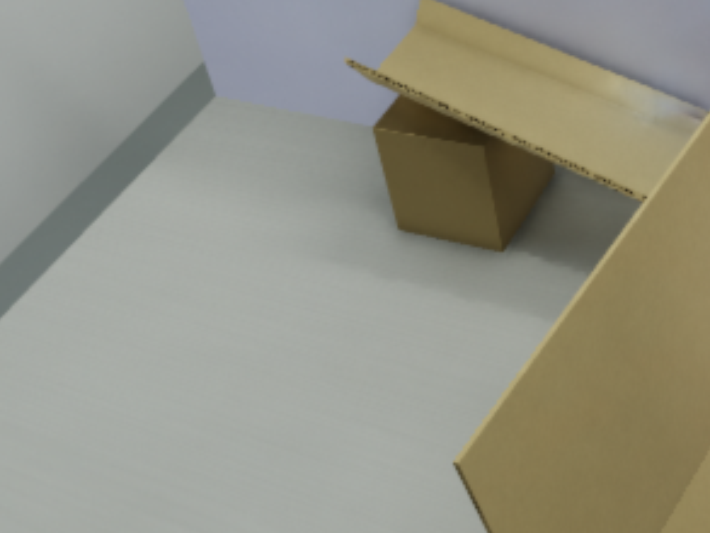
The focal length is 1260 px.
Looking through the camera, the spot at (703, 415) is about 95 cm away.
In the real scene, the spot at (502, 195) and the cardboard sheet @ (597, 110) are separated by 14 cm, point to point.
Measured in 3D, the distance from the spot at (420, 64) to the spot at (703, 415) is 61 cm.
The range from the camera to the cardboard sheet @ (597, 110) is 137 cm.
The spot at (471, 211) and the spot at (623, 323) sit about 58 cm from each other.
